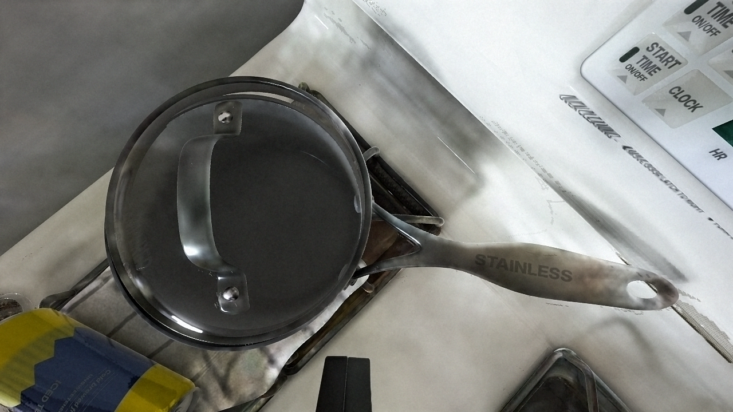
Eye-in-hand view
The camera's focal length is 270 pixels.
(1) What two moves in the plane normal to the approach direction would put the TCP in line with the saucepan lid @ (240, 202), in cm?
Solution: left 6.7; up 3.1
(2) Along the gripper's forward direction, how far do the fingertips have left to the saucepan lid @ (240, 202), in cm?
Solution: 8.4
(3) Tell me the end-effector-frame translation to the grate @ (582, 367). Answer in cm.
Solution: right 20.7; down 14.5; forward 12.3
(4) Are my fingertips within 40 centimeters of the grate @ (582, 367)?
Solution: Yes.
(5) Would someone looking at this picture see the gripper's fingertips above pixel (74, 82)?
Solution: No.
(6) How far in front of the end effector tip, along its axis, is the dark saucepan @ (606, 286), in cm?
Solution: 5.4
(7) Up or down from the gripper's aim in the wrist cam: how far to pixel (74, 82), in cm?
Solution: up 10.6
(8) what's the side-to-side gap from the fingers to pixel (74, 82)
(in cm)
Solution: left 25.3
